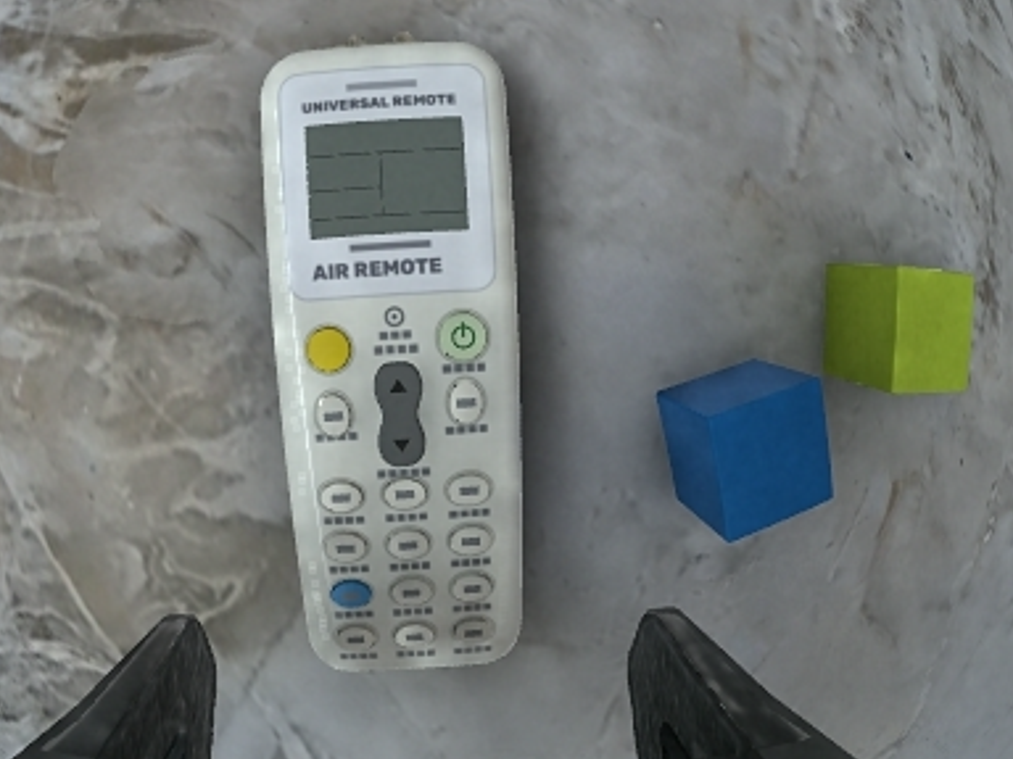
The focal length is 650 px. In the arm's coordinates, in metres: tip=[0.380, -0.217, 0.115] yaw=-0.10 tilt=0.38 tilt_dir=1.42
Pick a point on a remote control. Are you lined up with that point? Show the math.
Remote control: pixel (410, 372)
Where the gripper would land: (417, 567)
Error right in the image ≈ -0.001 m
Error up in the image ≈ 0.041 m
Image right, in the arm's axes = (cos(yaw), sin(yaw)) = (cos(-0.10), sin(-0.10)) = (0.995, -0.100)
Image up, in the arm's axes = (-sin(yaw), cos(yaw)) = (0.100, 0.995)
Move = error right · image right + error up · image up = -0.001 · (0.995, -0.100) + 0.041 · (0.100, 0.995) = (0.003, 0.041) m
Target = tip + move = (0.380, -0.217) + (0.003, 0.041) = (0.383, -0.176) m
Distance to move = √(0.003² + 0.041²) = 0.041 m
Lined up (within 0.02 m)? 0.041 ≥ 0.02, so no
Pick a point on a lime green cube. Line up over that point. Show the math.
Lime green cube: pixel (885, 317)
Where the gripper would land: (417, 567)
Error right in the image ≈ 0.108 m
Error up in the image ≈ 0.054 m
Image right, in the arm's axes = (cos(yaw), sin(yaw)) = (cos(-0.10), sin(-0.10)) = (0.995, -0.100)
Image up, in the arm's axes = (-sin(yaw), cos(yaw)) = (0.100, 0.995)
Move = error right · image right + error up · image up = 0.108 · (0.995, -0.100) + 0.054 · (0.100, 0.995) = (0.113, 0.043) m
Target = tip + move = (0.380, -0.217) + (0.113, 0.043) = (0.493, -0.174) m
Distance to move = √(0.113² + 0.043²) = 0.121 m
Lined up already (within 0.02 m)? 0.121 ≥ 0.02, so no
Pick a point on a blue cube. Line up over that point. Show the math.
Blue cube: pixel (737, 436)
Where the gripper would land: (417, 567)
Error right in the image ≈ 0.065 m
Error up in the image ≈ 0.029 m
Image right, in the arm's axes = (cos(yaw), sin(yaw)) = (cos(-0.10), sin(-0.10)) = (0.995, -0.100)
Image up, in the arm's axes = (-sin(yaw), cos(yaw)) = (0.100, 0.995)
Move = error right · image right + error up · image up = 0.065 · (0.995, -0.100) + 0.029 · (0.100, 0.995) = (0.068, 0.022) m
Target = tip + move = (0.380, -0.217) + (0.068, 0.022) = (0.448, -0.195) m
Distance to move = √(0.068² + 0.022²) = 0.071 m
Lined up already (within 0.02 m)? 0.071 ≥ 0.02, so no
